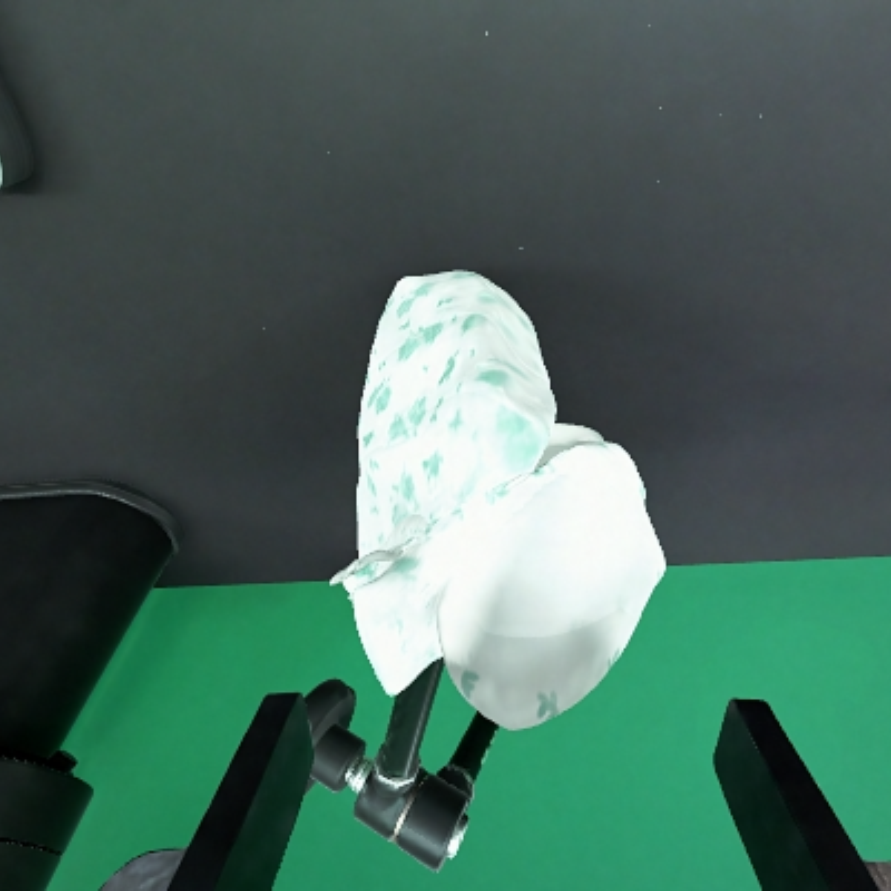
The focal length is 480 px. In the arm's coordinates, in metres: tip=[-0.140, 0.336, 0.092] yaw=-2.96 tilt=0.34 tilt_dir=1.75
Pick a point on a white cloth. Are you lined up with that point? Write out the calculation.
White cloth: pixel (453, 442)
Spot straight below the gripper: (509, 586)
Gap right in the picture ≈ -0.018 m
Gap up in the picture ≈ 0.006 m
Picture right, in the arm's axes = (cos(yaw), sin(yaw)) = (cos(-2.96), sin(-2.96)) = (-0.984, -0.181)
Picture up, in the arm's axes = (-sin(yaw), cos(yaw)) = (0.181, -0.984)
Move = gap right × picture right + gap up × picture up = -0.018 × (-0.984, -0.181) + 0.006 × (0.181, -0.984) = (0.019, -0.003) m
New position = tip + move = (-0.140, 0.336) + (0.019, -0.003) = (-0.121, 0.333) m
Distance to move = √(0.019² + (-0.003)²) = 0.019 m
Lined up (within 0.02 m)? 0.019 < 0.02, so yes
